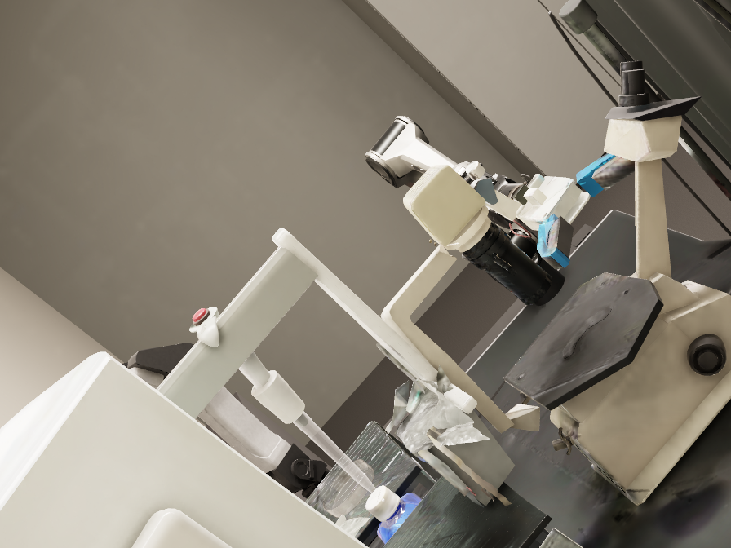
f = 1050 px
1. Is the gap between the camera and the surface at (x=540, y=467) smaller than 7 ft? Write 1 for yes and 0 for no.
1
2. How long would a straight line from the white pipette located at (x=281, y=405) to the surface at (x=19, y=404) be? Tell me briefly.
Around 5.7 ft.
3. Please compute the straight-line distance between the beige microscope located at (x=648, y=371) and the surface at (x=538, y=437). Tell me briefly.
Around 1.1 ft, point to point.
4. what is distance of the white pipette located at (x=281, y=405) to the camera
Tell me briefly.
Looks like 3.9 ft.
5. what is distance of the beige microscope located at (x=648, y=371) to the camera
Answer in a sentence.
Its depth is about 4.0 ft.
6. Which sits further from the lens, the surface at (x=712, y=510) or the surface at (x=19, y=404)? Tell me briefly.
The surface at (x=19, y=404), I'd say.
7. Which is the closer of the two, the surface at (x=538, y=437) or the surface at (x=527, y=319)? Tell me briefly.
Going with the surface at (x=538, y=437).
